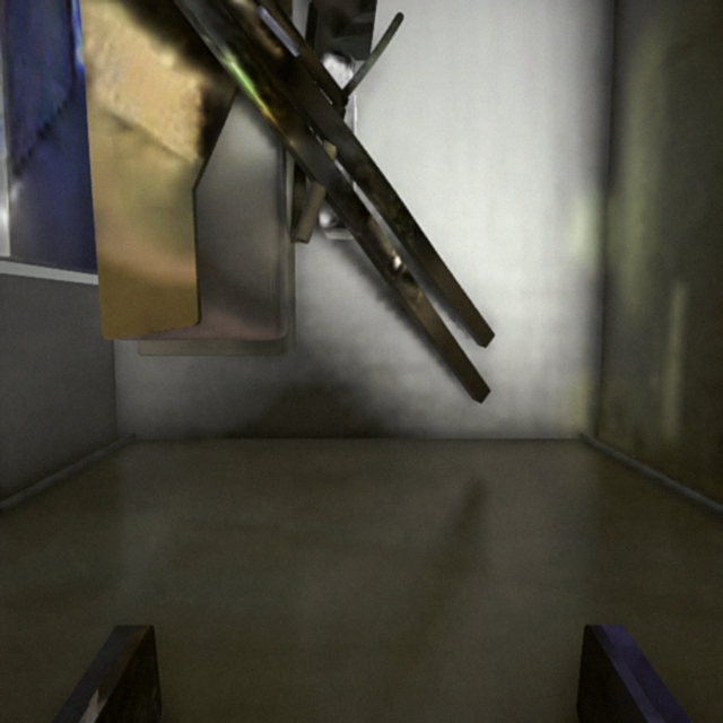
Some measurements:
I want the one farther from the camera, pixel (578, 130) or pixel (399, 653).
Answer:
pixel (578, 130)
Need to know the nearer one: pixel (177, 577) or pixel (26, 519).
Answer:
pixel (177, 577)
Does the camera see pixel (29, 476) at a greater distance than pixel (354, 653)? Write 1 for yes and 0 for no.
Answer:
1
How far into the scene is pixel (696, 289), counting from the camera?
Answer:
0.265 m
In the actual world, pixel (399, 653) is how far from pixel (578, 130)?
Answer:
0.340 m
